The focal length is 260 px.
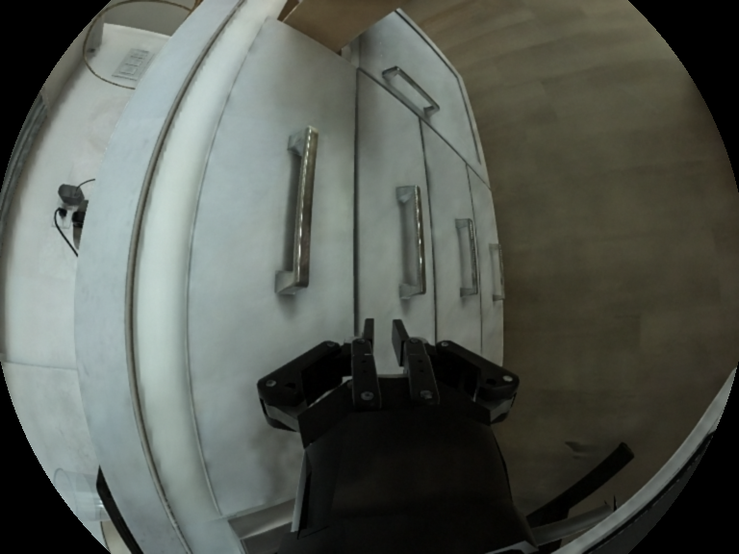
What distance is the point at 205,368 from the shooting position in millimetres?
148

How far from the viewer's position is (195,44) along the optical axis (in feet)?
0.408

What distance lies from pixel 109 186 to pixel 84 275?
0.183 feet

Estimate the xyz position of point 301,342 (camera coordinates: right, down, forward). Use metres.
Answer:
(-0.057, 0.055, 0.210)

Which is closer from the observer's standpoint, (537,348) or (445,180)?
(445,180)

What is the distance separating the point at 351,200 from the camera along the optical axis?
0.270 m

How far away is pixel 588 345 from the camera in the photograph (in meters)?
0.572

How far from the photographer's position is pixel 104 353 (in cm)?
8.9

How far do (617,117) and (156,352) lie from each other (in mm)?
1217

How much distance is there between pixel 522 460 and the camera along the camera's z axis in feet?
2.107

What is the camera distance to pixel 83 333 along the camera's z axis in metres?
0.080

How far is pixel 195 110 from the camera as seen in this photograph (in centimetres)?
16.5

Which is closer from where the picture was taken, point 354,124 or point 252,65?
point 252,65

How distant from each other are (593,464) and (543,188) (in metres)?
0.945

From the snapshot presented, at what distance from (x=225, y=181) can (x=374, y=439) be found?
0.644 feet

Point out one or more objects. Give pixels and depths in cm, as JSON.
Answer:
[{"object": "drawer", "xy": [493, 352], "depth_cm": 58.9}]

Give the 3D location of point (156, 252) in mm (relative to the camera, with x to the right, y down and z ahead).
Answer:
(-157, -18, 147)

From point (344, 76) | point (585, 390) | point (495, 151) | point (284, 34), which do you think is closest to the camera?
point (284, 34)
